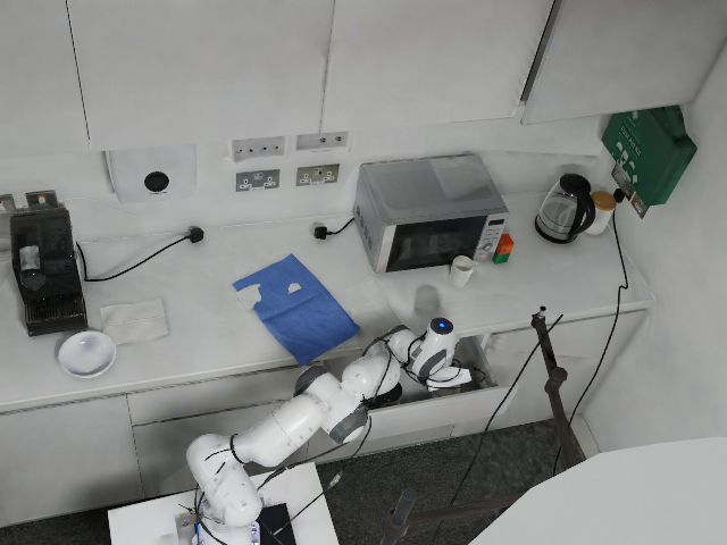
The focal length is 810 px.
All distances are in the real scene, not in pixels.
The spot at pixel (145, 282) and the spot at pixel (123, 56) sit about 0.92 meters from each other.
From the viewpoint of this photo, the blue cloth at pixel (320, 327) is 2.57 meters away.
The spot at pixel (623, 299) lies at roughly 2.83 meters from the camera.
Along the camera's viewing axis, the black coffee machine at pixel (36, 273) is 2.28 meters out.
